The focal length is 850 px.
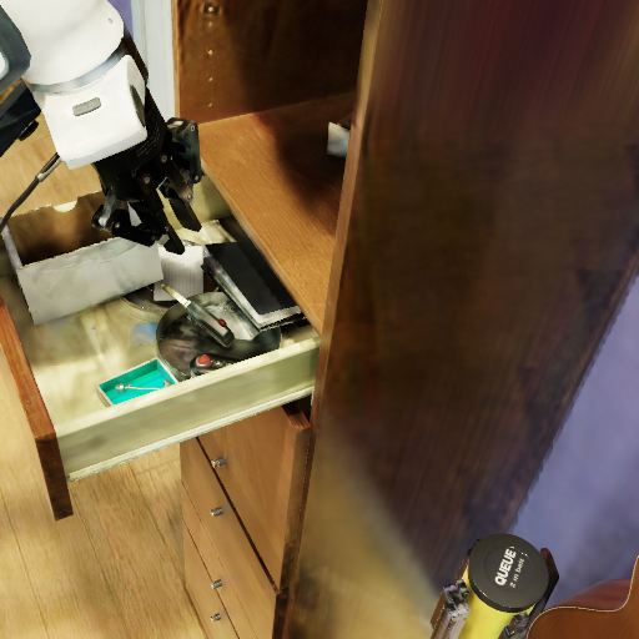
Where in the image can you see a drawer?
(197,574)

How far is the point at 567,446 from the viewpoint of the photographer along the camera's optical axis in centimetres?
114.9

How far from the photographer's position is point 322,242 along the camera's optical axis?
2.735 ft

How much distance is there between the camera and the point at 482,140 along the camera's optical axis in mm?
659

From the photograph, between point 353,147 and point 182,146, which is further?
point 182,146

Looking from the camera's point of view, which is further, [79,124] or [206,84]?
[206,84]

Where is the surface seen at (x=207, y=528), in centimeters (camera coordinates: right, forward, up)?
(-18.1, 137.4, -34.0)

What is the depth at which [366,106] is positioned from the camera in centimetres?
57.8

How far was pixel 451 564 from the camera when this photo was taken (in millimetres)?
1311

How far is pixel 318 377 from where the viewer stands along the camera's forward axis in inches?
31.33

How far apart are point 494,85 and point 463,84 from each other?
3.1cm

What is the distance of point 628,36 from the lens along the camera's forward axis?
65.8 centimetres

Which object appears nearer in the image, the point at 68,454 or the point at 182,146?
the point at 68,454

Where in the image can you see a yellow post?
(506,605)

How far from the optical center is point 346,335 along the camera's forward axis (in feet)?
2.466

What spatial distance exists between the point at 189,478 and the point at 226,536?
0.163 m

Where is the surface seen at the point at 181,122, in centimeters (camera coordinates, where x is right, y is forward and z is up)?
(-12.4, 76.1, 17.7)

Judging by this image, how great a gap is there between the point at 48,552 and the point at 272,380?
3.846 feet

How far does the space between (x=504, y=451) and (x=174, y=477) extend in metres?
1.012
